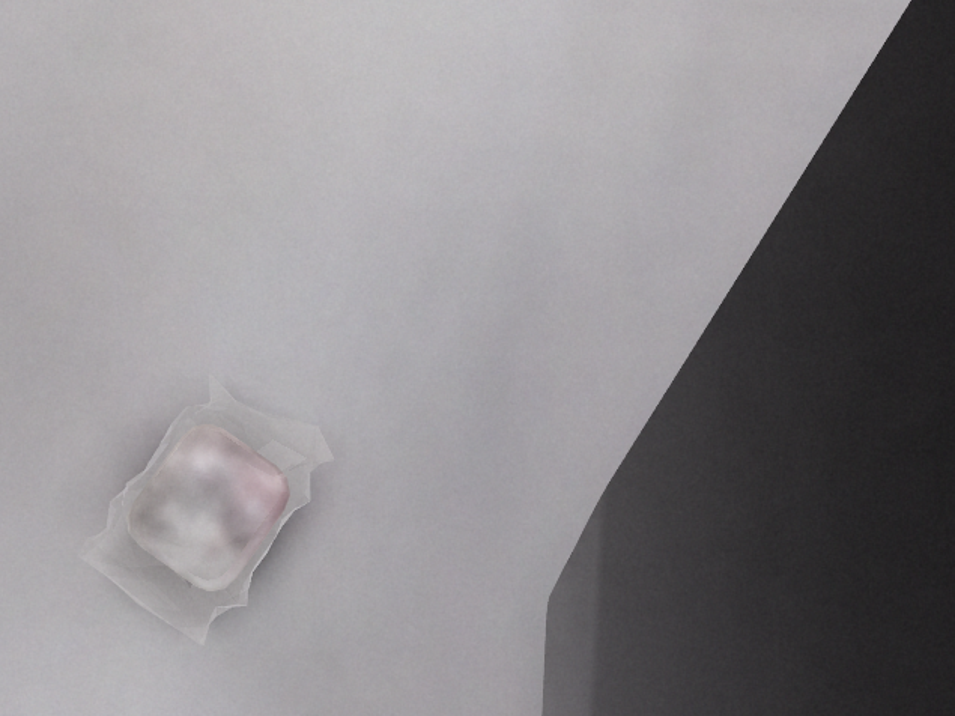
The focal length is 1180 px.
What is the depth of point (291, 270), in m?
0.140
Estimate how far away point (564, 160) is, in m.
0.144
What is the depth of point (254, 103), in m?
0.146
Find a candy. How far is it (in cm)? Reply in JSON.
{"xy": [188, 513], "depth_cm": 12.4}
